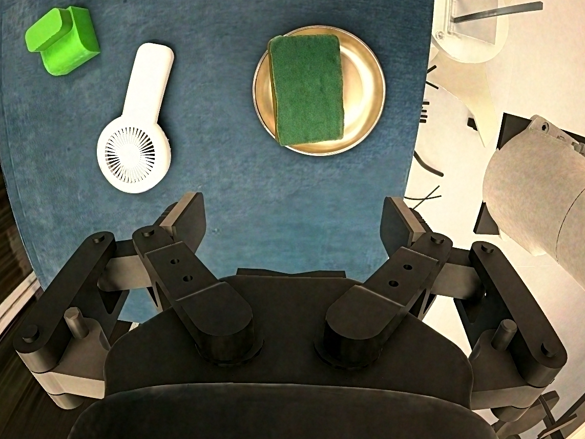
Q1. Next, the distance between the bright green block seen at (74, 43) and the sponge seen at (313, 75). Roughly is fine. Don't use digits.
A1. twenty-seven centimetres

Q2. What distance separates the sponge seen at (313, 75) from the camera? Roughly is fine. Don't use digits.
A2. twenty-seven centimetres

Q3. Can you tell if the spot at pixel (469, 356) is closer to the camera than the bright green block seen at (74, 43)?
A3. yes

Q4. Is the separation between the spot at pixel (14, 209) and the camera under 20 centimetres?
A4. no

